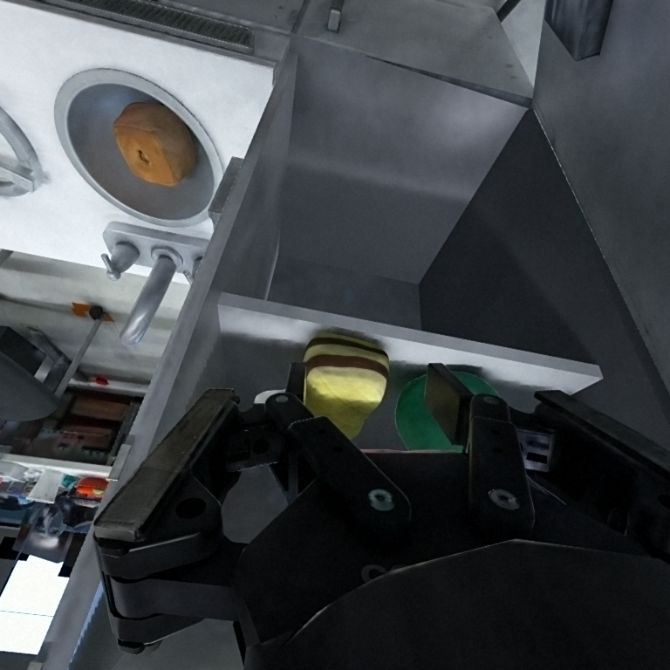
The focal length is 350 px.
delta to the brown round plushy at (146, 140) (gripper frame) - 19 cm to the left, 15 cm up and 24 cm forward
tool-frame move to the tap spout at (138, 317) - 19 cm to the left, 1 cm down and 17 cm forward
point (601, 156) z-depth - 23 cm
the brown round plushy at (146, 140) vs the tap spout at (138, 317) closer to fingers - the tap spout
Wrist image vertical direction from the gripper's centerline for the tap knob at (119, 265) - up
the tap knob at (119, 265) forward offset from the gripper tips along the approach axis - 28 cm
